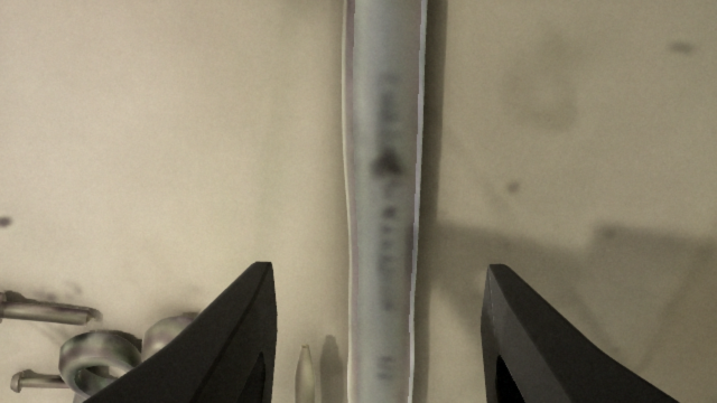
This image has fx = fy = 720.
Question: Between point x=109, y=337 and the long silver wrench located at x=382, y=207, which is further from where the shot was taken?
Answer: Point x=109, y=337

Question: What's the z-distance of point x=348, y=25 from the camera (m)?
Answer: ~0.134 metres

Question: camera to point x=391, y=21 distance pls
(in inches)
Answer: ~5.2 inches

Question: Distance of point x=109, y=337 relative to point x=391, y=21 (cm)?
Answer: ~11.5 centimetres

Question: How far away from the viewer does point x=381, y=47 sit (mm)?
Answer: ~136 millimetres

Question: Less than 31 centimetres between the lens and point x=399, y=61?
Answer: Yes

